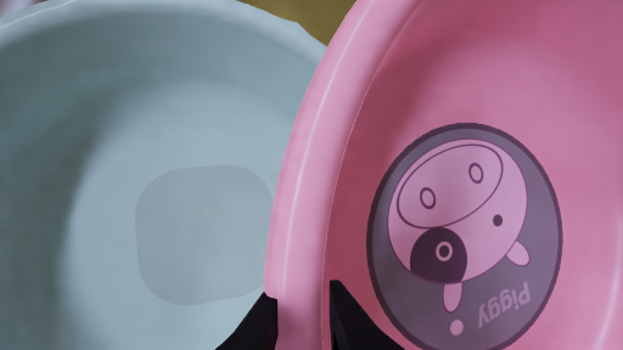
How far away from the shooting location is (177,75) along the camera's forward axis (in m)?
0.322

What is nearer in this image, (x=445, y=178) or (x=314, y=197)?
(x=314, y=197)

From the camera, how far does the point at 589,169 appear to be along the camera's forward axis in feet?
0.937

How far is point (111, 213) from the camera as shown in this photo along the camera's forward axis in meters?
0.333

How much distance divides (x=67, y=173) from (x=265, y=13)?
213mm

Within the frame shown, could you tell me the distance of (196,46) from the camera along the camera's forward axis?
0.283 m

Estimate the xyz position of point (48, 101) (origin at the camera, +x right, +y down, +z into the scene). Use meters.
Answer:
(-0.189, -0.053, 0.277)

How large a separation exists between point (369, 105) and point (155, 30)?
153 mm

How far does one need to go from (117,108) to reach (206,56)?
96mm

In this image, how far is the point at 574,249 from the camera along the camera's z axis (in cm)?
28.6

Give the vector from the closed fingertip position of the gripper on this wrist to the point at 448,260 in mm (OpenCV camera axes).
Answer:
(91, 19, 136)

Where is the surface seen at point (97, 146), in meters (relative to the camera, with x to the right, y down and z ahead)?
(-0.183, -0.024, 0.330)

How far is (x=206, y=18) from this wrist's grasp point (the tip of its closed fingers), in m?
0.205

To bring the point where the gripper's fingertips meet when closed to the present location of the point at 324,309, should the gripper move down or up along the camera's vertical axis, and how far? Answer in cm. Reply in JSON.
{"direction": "down", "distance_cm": 3.9}

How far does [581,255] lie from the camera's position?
28.7 cm

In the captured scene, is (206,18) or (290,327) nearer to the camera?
(290,327)

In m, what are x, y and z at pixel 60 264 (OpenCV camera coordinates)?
(-0.208, 0.074, 0.320)

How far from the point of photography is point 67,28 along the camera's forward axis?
23.1cm

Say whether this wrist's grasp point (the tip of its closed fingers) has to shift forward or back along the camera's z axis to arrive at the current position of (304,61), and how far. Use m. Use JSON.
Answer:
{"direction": "forward", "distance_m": 0.155}

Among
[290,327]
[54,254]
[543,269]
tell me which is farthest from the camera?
[54,254]

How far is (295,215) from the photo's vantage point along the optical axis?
10.0 cm

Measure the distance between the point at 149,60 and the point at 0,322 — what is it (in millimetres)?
223

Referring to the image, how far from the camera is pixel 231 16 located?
0.251 m

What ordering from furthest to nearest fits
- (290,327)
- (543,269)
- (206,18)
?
(543,269)
(206,18)
(290,327)

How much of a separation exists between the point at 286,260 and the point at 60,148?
296 mm

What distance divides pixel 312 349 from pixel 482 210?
200 mm
